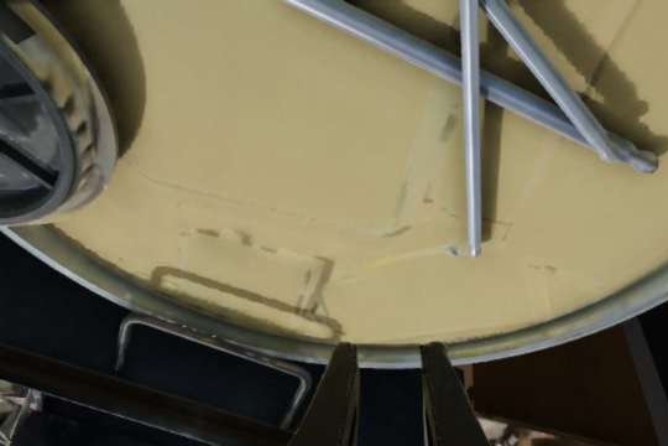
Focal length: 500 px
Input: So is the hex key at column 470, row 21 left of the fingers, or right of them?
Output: Relative to the end effector, the hex key at column 470, row 21 falls on the right.
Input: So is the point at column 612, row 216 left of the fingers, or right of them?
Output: Relative to the end effector, the point at column 612, row 216 falls on the right.
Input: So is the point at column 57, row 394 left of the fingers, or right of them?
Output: Relative to the end effector, the point at column 57, row 394 falls on the left.
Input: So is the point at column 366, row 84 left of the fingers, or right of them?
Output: Relative to the end effector, the point at column 366, row 84 falls on the left.
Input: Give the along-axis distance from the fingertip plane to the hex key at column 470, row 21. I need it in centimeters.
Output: Ignoring sideways offset, the hex key at column 470, row 21 is ahead of the fingertips along the gripper's axis by 8.6 cm.
